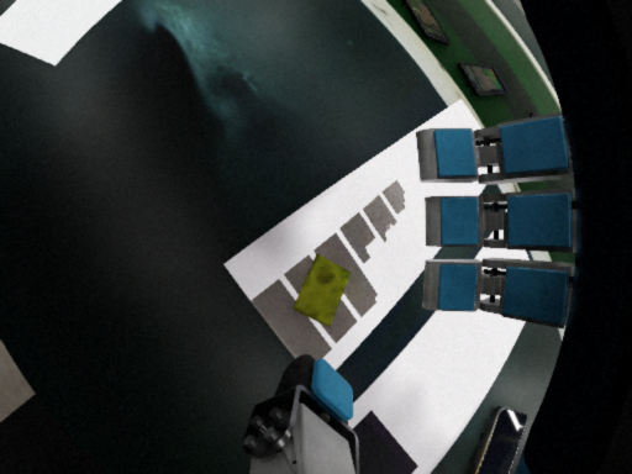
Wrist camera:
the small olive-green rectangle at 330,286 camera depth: 0.184 m.
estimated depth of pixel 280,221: 0.183 m.
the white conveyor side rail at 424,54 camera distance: 0.295 m.
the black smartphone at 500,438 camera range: 0.220 m.
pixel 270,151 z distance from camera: 0.189 m.
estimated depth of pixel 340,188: 0.204 m.
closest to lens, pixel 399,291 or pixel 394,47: Pixel 399,291.
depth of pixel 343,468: 0.073 m.
